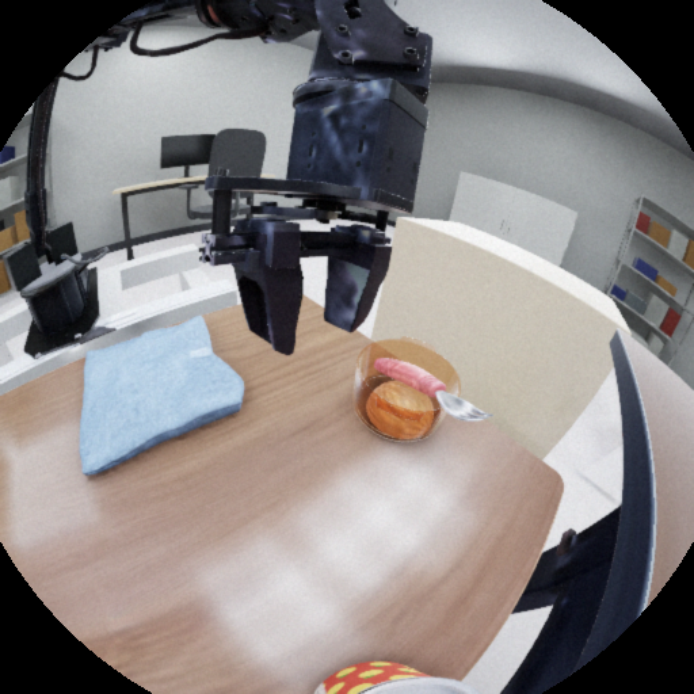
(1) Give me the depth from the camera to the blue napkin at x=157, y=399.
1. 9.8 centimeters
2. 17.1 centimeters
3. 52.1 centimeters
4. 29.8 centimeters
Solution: 2. 17.1 centimeters
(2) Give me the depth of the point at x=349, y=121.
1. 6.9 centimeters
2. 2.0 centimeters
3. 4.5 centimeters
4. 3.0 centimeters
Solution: 1. 6.9 centimeters
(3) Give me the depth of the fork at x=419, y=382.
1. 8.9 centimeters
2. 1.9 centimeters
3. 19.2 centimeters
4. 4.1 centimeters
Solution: 3. 19.2 centimeters
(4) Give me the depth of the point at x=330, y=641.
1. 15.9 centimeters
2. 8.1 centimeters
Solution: 2. 8.1 centimeters
